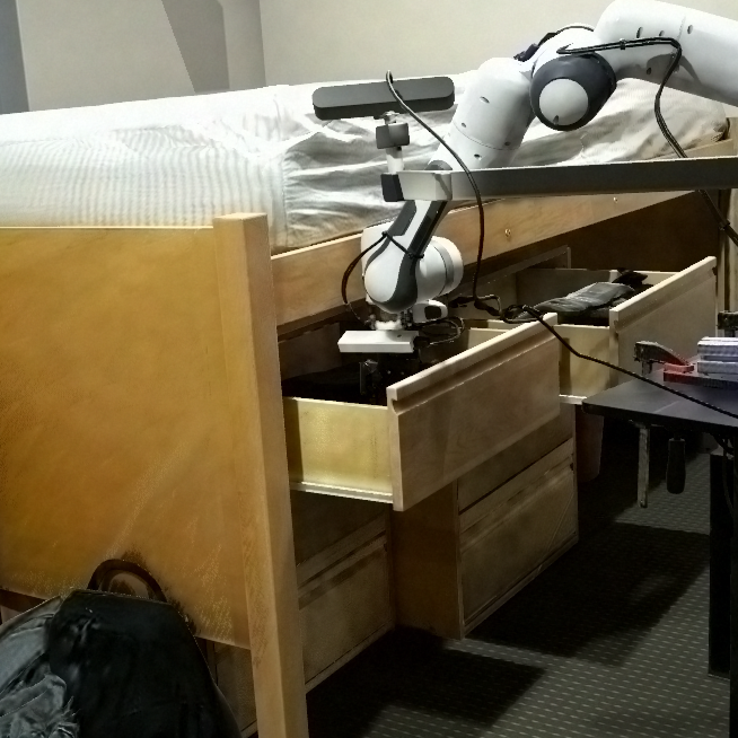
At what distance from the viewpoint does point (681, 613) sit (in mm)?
2951

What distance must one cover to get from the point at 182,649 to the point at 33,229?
76.9 cm

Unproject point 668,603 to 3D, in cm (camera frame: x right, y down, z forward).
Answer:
(66.9, 52.4, 300.7)

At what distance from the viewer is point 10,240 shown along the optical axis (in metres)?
2.337

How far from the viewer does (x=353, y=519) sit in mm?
2757

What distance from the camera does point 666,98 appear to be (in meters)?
3.329

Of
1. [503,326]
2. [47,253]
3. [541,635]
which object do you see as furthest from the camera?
[541,635]

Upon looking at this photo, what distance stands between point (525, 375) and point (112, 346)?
0.750 m

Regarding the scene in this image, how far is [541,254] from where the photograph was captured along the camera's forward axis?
3.105m

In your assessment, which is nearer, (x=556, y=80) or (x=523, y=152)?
(x=556, y=80)

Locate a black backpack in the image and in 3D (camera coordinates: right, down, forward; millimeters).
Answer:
(170, 709), at (-337, 579, 2247)

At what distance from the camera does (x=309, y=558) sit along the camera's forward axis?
263.1 centimetres

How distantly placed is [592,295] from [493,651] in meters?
0.775

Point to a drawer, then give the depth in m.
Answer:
(508, 556), 3.057 m

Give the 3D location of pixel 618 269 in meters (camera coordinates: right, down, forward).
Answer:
(0.582, -0.233, 3.147)

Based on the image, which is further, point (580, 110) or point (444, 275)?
point (444, 275)

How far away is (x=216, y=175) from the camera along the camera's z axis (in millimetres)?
2145

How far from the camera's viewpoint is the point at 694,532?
342.3 centimetres

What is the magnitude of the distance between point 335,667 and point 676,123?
5.340 ft
